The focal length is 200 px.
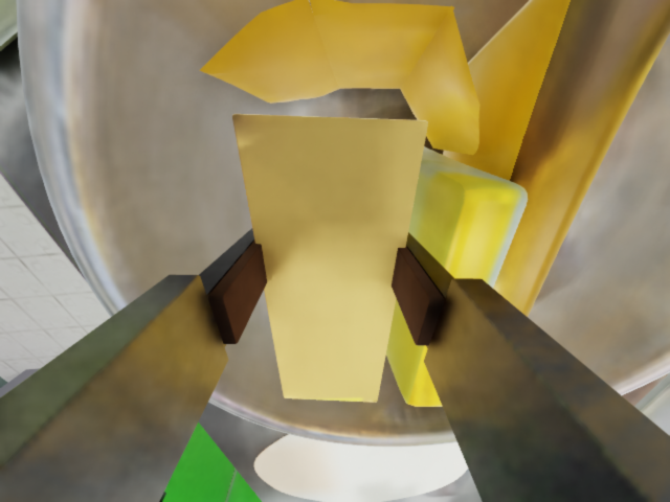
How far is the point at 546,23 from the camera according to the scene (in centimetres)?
6.1

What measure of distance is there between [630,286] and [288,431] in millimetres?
241

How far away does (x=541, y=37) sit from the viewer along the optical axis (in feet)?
0.206

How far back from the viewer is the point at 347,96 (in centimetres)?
13.5

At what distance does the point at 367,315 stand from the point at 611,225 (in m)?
0.191

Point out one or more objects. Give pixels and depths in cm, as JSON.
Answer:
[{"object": "yellow pack", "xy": [364, 35], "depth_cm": 6.3}]

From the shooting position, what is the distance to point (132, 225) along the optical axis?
81 mm

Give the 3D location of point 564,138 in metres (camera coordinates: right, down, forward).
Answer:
(0.078, -0.038, 0.069)

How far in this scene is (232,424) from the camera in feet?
1.089

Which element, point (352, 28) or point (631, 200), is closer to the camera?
point (352, 28)

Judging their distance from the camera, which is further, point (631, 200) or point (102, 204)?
point (631, 200)

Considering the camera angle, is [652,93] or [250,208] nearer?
[250,208]

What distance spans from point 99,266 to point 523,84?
163mm

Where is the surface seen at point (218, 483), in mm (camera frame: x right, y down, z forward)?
(-625, 1248, 1090)

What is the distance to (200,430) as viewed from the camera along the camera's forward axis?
4.310ft

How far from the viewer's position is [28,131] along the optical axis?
5.65 inches

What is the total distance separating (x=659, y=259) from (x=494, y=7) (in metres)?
0.172

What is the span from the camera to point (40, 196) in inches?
6.45
